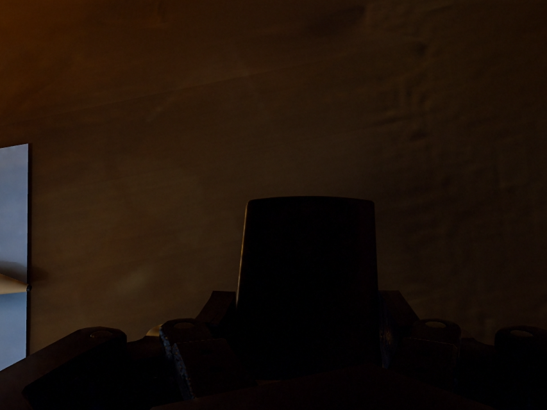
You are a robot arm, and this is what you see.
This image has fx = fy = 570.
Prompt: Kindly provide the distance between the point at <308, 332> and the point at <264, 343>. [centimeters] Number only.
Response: 1.4

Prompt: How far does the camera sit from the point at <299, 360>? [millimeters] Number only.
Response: 169

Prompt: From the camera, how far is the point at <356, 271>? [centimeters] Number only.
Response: 18.5

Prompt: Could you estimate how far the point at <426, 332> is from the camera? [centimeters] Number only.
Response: 13.2

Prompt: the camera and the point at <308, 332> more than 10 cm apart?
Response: Yep.

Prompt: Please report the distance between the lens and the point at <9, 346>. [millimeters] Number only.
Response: 248

